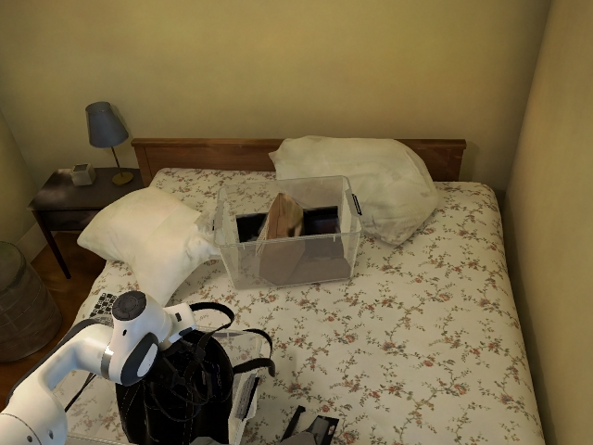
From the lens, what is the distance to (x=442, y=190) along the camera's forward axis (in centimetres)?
241.7

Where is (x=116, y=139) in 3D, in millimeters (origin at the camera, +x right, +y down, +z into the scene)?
(-979, -451, 2684)

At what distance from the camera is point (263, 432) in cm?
147.7

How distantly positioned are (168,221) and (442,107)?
1.381 m

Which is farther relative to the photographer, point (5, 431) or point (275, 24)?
point (275, 24)

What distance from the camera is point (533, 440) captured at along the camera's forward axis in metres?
1.448

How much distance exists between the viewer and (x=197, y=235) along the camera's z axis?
6.060ft

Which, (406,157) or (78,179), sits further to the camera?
(78,179)

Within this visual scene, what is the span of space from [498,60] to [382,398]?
1.532 metres

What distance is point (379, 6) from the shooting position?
2.171 meters

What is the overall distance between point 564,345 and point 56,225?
101.91 inches

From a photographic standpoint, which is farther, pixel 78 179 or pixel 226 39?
pixel 78 179

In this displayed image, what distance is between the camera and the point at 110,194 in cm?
282.9

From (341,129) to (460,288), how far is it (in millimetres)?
1052

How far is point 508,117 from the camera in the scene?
7.751 ft

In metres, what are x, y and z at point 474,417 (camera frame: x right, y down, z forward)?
(0.524, 0.574, 1.500)

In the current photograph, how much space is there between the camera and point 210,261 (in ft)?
6.814
